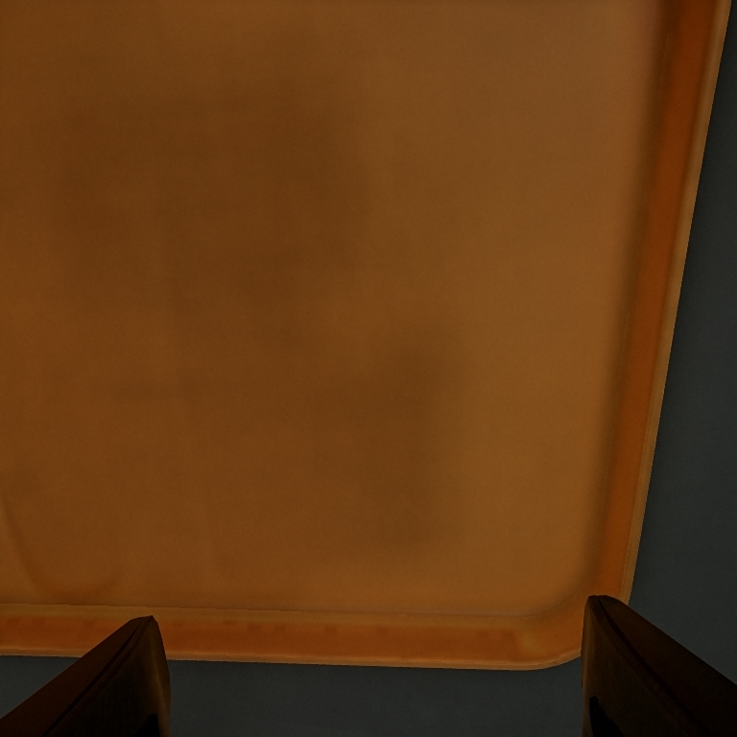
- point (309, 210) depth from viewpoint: 18.3 cm
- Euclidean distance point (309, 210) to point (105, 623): 14.7 cm
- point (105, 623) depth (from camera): 22.9 cm
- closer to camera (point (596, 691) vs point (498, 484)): Point (596, 691)
